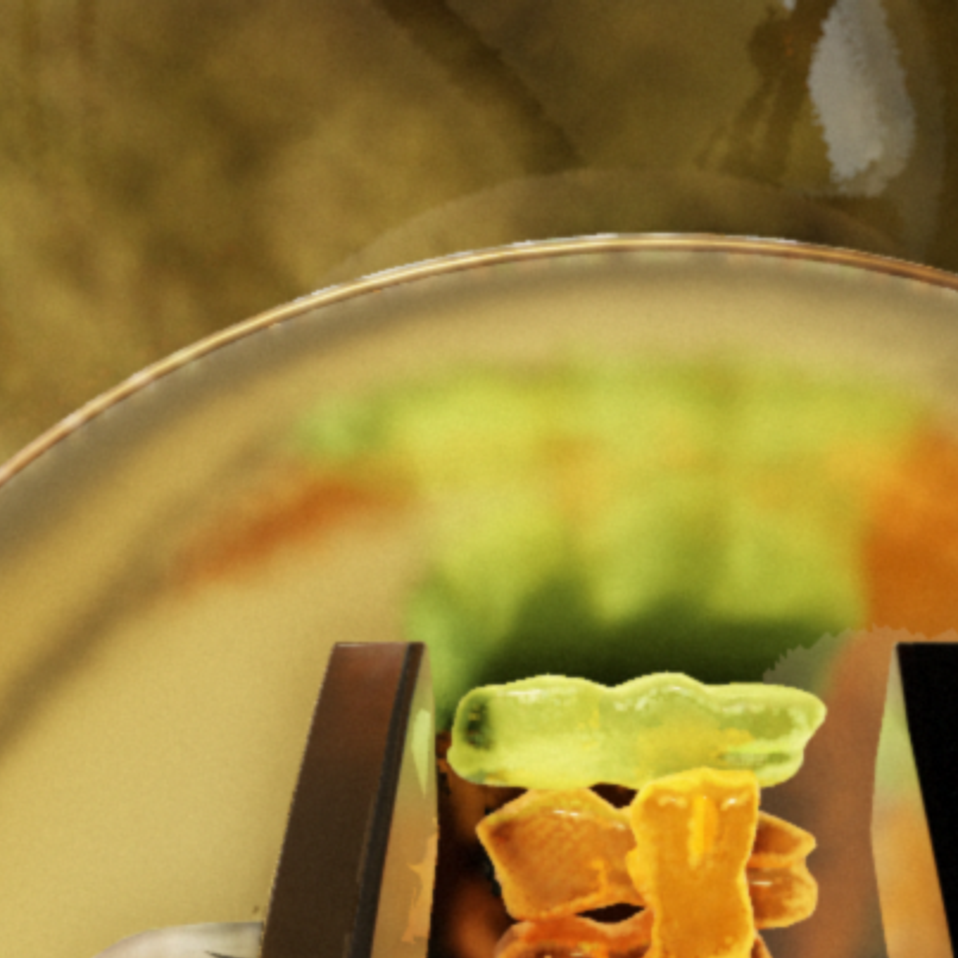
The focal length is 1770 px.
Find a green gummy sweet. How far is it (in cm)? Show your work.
Pixel: (495, 723)
Endpoints: (451, 735), (817, 727)
Size in the image = √((817 − 451)² + (735 − 727)²) = 366 px
Real size ≈ 3.2 cm
Distance from the camera = focal length × real size ÷ size in the image = 1770 × 3.2 ÷ 366 = 15.5 cm
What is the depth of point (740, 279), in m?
0.115
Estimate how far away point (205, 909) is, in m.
0.155
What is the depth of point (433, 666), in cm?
15.8
